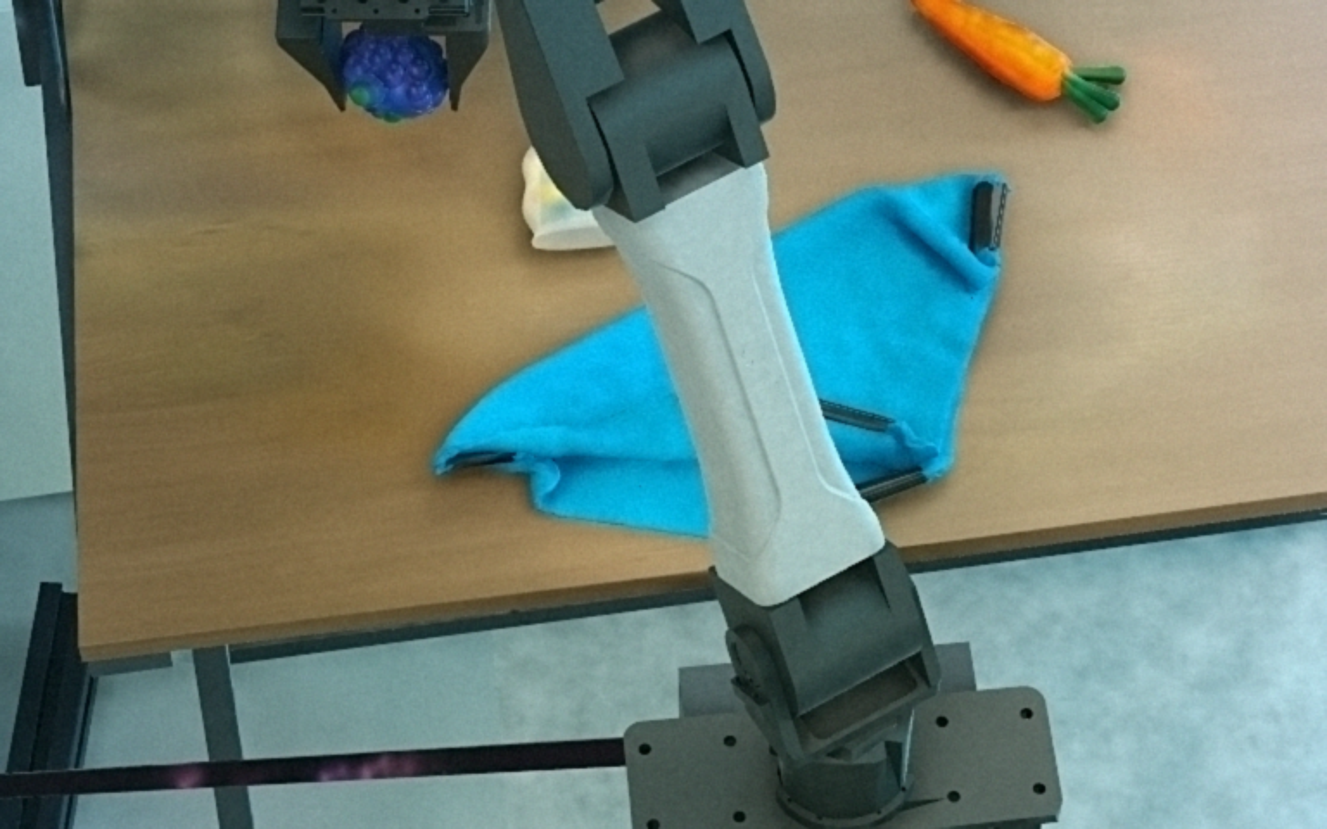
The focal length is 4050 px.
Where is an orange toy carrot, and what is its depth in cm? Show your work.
Pixel: (985, 35)
Edge pixels: (929, 22), (1119, 100)
Size in the image = √((1119 − 929)² + (100 − 22)²) = 205 px
Physical size ≈ 11.0 cm
Distance = focal length × physical size / size in the image = 4050 × 11.0 / 205 = 217.3 cm
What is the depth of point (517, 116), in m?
2.108
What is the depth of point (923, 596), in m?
2.811
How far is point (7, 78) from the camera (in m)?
2.463
